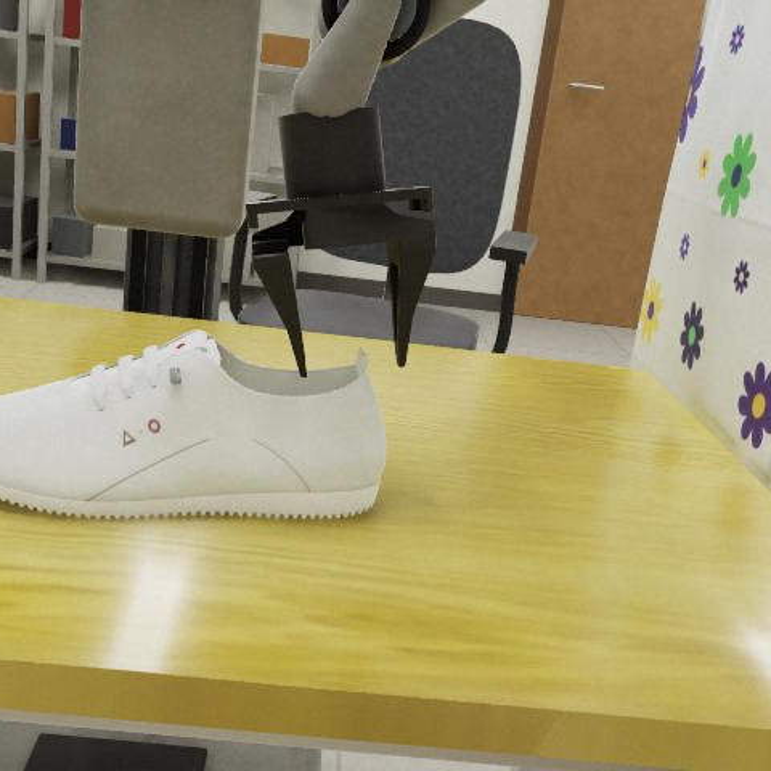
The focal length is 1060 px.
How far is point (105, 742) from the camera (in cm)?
124.1
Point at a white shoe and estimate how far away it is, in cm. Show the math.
Position in the image: (219, 453)
Edges: (150, 345), (150, 513)
Size in pixels = 513 - 345 = 168 px
True size ≈ 9.7 cm
Depth = focal length * true size / size in pixels = 1060 * 9.7 / 168 = 61.2 cm
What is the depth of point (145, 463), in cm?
57.5
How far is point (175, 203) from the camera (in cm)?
104.3
